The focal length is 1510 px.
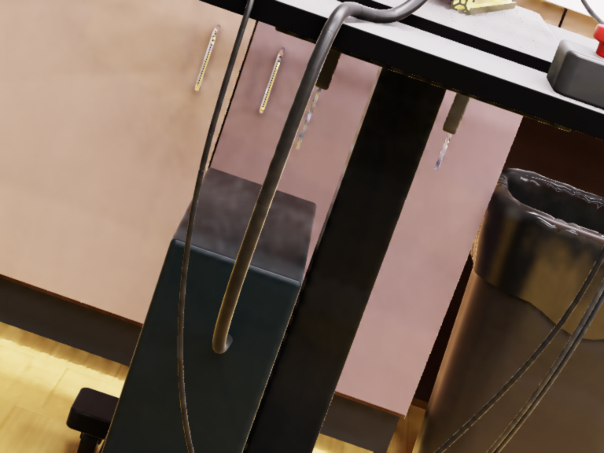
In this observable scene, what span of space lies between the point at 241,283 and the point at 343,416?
3.527ft

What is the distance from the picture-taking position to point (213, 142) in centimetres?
237.9

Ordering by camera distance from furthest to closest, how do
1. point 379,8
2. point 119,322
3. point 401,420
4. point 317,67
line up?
point 401,420, point 119,322, point 379,8, point 317,67

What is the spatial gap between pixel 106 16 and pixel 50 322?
21.79 inches

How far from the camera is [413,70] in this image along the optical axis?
4.868 feet

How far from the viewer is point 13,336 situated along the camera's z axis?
8.335ft

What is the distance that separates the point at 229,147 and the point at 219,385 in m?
0.721

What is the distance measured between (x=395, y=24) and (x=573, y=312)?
2.942 ft

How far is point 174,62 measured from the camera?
234.9 centimetres

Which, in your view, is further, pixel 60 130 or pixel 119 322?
pixel 119 322

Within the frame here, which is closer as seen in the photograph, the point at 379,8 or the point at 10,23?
the point at 379,8

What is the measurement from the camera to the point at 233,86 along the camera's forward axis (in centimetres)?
235.3

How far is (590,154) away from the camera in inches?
107.34

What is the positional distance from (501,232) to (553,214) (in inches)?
9.88

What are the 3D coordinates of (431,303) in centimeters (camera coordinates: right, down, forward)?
(20.7, 12.4, 242.1)

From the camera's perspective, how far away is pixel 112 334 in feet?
8.421

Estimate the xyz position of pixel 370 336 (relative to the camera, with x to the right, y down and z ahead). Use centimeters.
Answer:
(11.0, 17.8, 244.4)

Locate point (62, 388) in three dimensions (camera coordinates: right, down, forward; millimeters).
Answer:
(-383, 258, 2418)

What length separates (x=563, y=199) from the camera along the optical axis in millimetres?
2559

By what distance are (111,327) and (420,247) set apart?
554mm

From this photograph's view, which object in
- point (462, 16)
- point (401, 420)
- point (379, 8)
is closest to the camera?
point (379, 8)

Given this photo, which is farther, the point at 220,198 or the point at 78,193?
the point at 78,193

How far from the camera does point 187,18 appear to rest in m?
2.329
